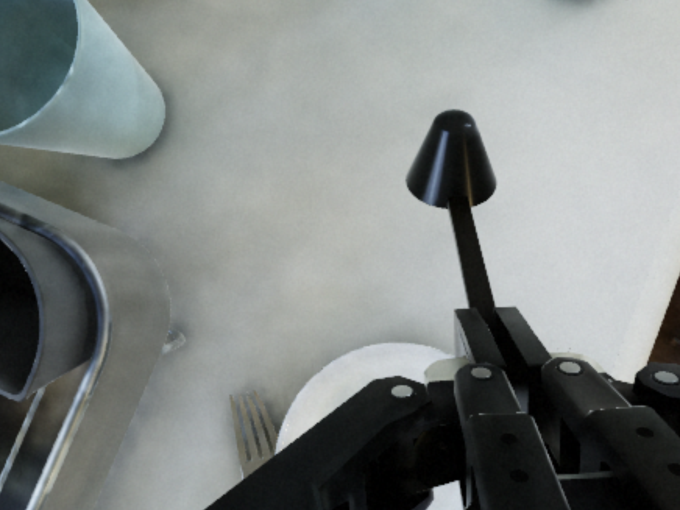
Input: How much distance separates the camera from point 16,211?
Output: 0.243 meters
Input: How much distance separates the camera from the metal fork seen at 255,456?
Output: 0.349 meters
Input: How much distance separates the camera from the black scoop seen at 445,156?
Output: 0.200 meters
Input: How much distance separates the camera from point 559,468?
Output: 0.125 meters
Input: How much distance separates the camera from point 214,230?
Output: 0.357 meters
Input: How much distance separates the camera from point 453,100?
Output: 0.344 meters
